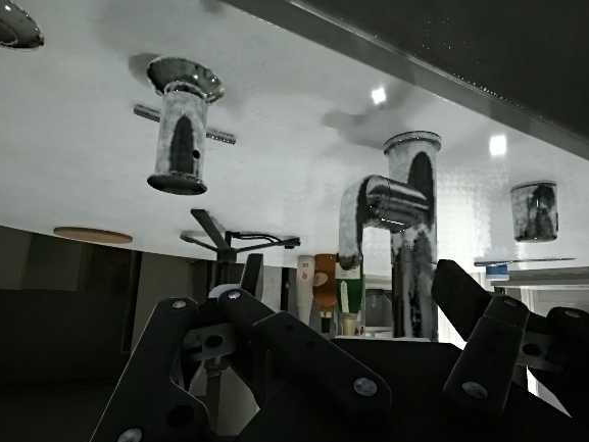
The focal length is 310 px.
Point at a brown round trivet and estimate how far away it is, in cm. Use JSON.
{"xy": [78, 232], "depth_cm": 76.7}
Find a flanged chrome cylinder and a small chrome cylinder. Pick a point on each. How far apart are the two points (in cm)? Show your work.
Flanged chrome cylinder: pixel (177, 175), depth ≈ 19.2 cm
Small chrome cylinder: pixel (540, 204), depth ≈ 36.6 cm
Difference in the image plane ≈ 35.9 cm
Depth difference = 36.6 - 19.2 = 17.4 cm
Total distance = sqrt(difference in the image plane^2 + depth difference^2) = sqrt(35.9^2 + 17.4^2) = 39.9 cm
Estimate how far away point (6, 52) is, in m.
0.200
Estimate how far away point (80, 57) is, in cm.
20.2
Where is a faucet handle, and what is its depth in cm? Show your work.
Location: (363, 206)
Opposite edges: (341, 269), (373, 174)
Size in pixels = sqrt((373 - 341)^2 + (269 - 174)^2) = 100 px
Real size ≈ 8.1 cm
Distance = focal length * real size / size in pixels = 310 * 8.1 / 100 = 25.1 cm
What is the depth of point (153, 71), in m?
0.206
